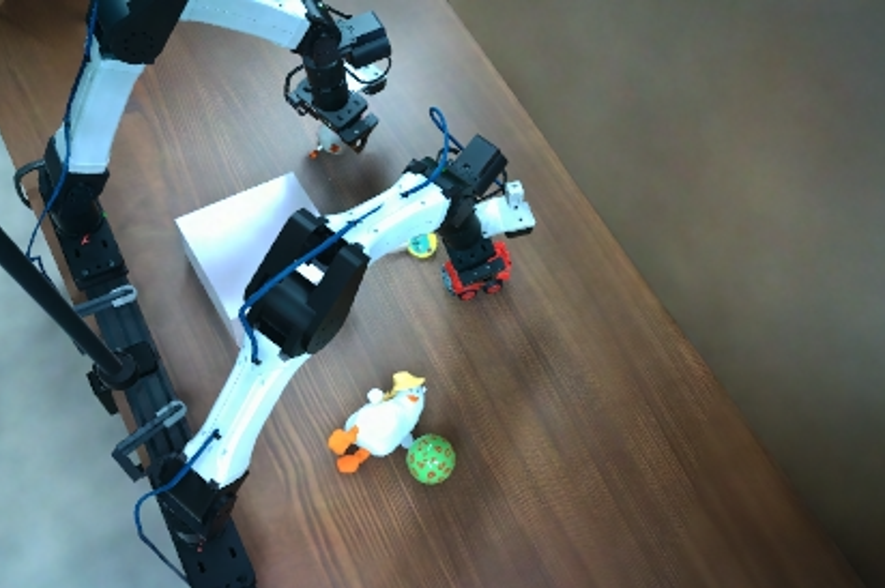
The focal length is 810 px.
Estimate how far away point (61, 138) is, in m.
1.068
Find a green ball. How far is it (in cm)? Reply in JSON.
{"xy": [422, 462], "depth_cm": 108.0}
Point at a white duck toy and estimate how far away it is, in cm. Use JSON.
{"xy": [396, 423], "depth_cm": 109.2}
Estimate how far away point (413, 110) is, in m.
1.438
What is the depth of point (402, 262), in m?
1.290
